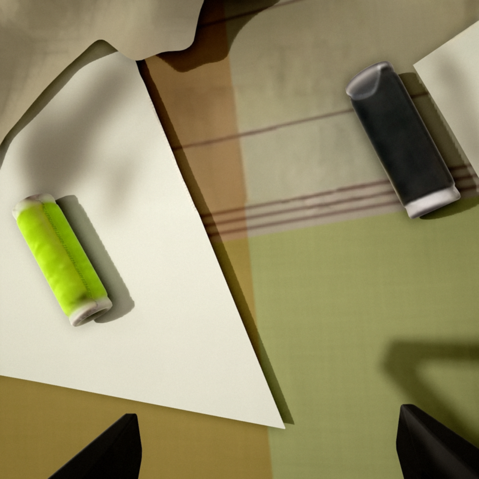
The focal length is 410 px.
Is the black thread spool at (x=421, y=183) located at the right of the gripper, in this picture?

Yes.

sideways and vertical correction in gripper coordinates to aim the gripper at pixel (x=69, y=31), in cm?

Left: 9.5 cm, then up: 10.9 cm.

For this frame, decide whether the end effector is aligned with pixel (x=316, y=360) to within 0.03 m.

No.

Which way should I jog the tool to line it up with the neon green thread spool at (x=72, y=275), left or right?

Left.

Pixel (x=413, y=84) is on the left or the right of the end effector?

Right.

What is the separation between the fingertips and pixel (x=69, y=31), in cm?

Around 20.2 cm.

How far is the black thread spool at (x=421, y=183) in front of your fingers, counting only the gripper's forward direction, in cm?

Around 8.2 cm.

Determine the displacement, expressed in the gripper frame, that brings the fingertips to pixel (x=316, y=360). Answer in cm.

Right: 2.7 cm, then down: 3.6 cm, then forward: 7.8 cm.

